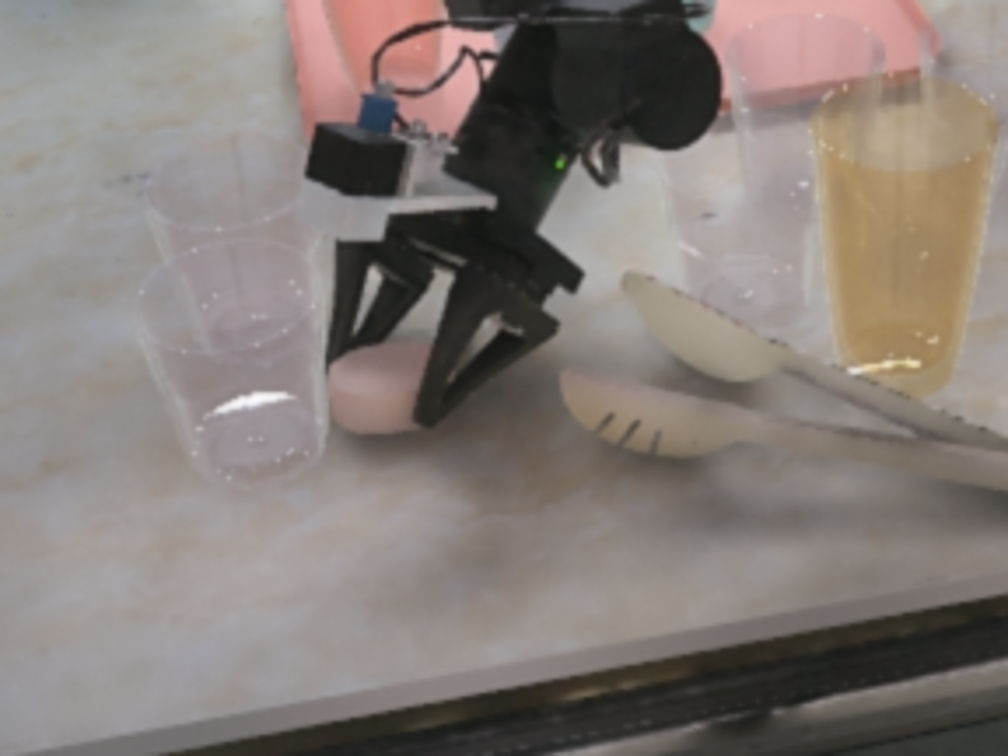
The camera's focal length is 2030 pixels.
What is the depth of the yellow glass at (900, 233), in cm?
91.7
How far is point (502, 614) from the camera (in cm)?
86.2
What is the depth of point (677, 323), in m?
0.982
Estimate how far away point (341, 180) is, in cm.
87.4
